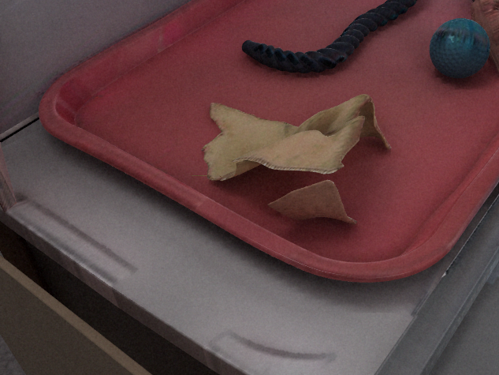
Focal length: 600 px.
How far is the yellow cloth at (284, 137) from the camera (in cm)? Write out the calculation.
True size ≈ 10.9 cm
Endpoints: (209, 142), (381, 132)
Size in pixels = √((381 - 209)² + (142 - 132)²) = 172 px
Distance from the camera = focal length · true size / size in pixels = 600 · 10.9 / 172 = 38.0 cm
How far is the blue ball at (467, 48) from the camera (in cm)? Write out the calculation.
True size ≈ 4.0 cm
Endpoints: (429, 48), (490, 48)
Size in pixels = 490 - 429 = 61 px
Distance from the camera = focal length · true size / size in pixels = 600 · 4.0 / 61 = 39.3 cm
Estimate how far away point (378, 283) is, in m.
0.301
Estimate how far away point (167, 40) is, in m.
0.482
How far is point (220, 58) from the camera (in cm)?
46.5
